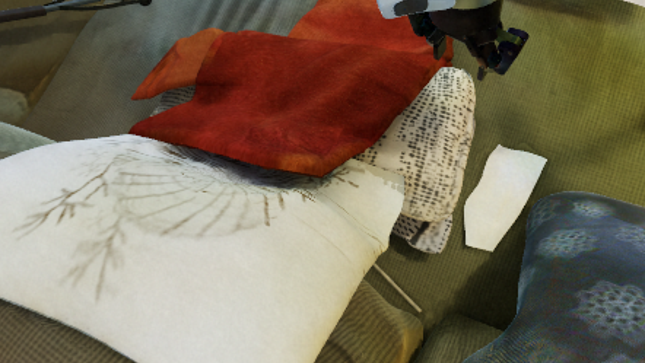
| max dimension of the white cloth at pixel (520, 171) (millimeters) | 182 |
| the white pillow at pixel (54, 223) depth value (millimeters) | 375 |
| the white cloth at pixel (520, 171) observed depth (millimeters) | 718 |
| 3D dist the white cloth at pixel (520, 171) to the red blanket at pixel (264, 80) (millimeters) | 448 |
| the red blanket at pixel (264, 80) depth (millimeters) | 677 |
